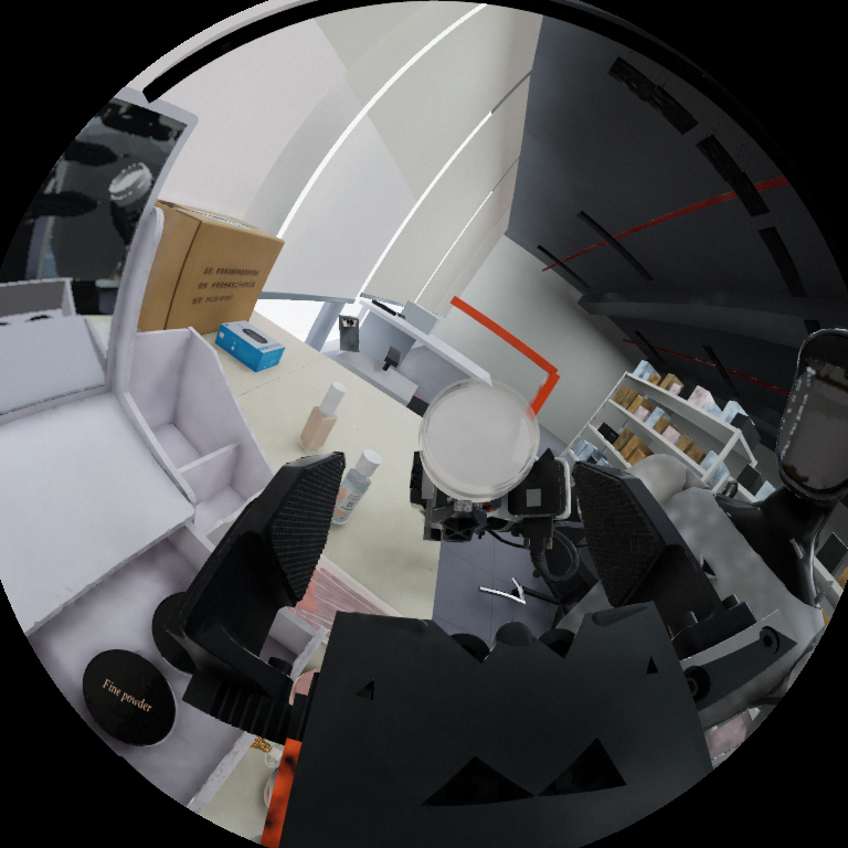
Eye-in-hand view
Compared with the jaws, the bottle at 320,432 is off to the left.
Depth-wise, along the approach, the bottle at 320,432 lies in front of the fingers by 27.4 cm.
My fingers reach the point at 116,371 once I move 23.3 cm to the left, 3.0 cm up and 4.1 cm forward.
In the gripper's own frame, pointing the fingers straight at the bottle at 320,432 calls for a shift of 17.5 cm to the left and 13.5 cm down.
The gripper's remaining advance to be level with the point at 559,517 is 7.3 cm.
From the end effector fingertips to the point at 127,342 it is 21.3 cm.
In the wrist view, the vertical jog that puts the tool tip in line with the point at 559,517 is 9.2 cm down.
